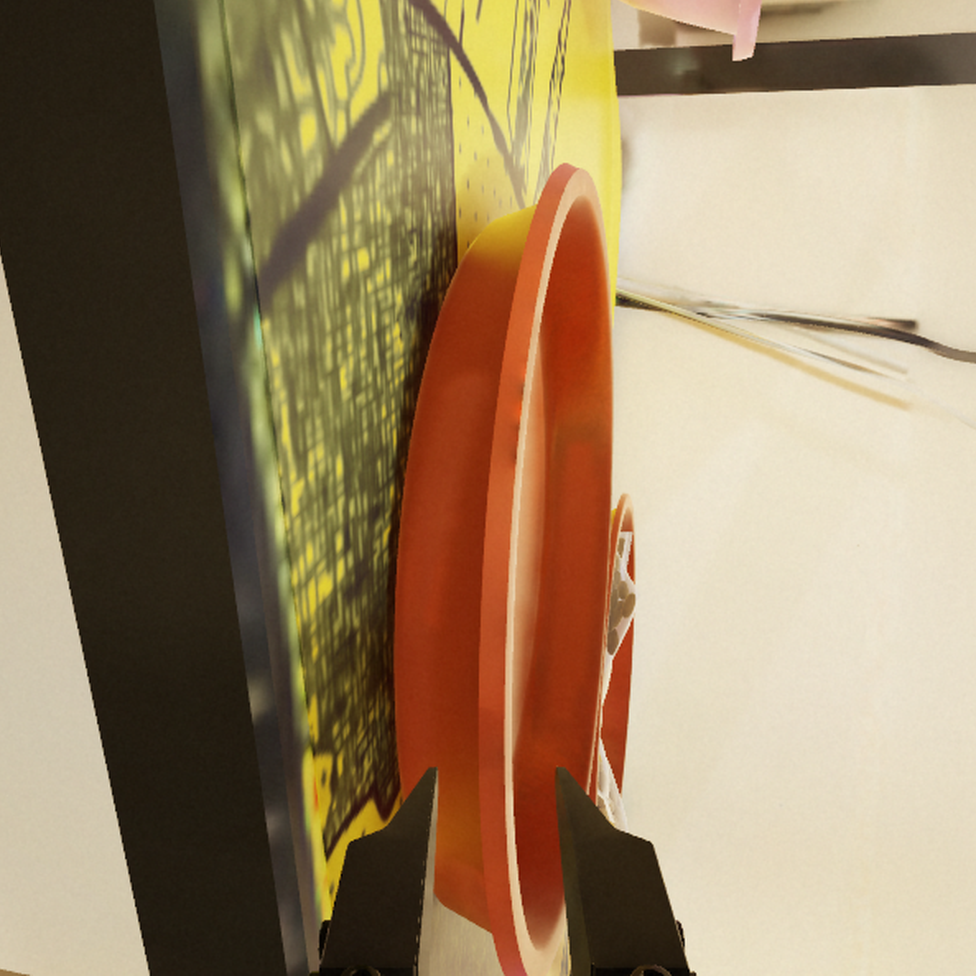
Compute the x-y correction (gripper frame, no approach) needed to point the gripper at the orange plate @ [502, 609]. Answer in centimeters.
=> 0.1 centimeters right and 2.9 centimeters up.
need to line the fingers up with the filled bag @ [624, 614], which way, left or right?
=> Right.
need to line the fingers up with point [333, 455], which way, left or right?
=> Left.
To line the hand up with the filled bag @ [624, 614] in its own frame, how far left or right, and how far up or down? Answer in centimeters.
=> 7.2 centimeters right and 8.5 centimeters down.
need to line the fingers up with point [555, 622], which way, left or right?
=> Right.
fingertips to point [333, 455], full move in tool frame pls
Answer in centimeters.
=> 3.1 centimeters left, 6.2 centimeters up and 0.7 centimeters forward.
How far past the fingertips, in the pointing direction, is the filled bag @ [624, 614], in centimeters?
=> Approx. 27.9 centimeters.
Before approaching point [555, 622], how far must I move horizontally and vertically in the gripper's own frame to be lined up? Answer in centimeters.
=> 3.1 centimeters right and 6.4 centimeters down.
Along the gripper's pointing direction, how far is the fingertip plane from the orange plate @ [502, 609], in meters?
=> Approx. 0.010 meters.
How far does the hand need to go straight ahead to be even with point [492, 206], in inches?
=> Approx. 5.4 inches.
